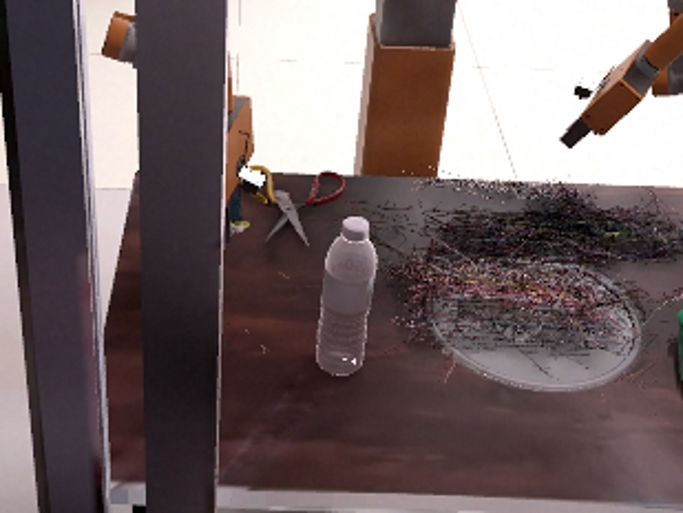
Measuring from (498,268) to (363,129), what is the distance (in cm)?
46.4

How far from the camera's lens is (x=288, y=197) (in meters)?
1.898

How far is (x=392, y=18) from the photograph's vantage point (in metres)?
1.980

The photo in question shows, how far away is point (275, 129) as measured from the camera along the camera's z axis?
11.558 ft

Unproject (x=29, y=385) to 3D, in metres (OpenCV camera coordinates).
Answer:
(-0.291, 0.121, 1.094)

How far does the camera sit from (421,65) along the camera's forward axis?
2.027 metres

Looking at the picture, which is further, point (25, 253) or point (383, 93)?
point (383, 93)

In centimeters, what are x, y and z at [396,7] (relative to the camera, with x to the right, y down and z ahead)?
(9.2, -41.5, 196.9)

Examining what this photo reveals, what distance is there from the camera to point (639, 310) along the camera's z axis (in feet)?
5.665

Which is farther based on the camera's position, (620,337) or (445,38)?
(445,38)

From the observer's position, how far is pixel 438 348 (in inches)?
64.33

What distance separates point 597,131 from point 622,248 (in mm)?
202

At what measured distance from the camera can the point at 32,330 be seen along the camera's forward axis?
3.584ft

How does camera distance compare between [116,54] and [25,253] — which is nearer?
[25,253]

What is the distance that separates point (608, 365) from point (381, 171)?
65.9 centimetres

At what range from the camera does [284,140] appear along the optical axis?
347.5 centimetres

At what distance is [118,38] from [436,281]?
0.587 m
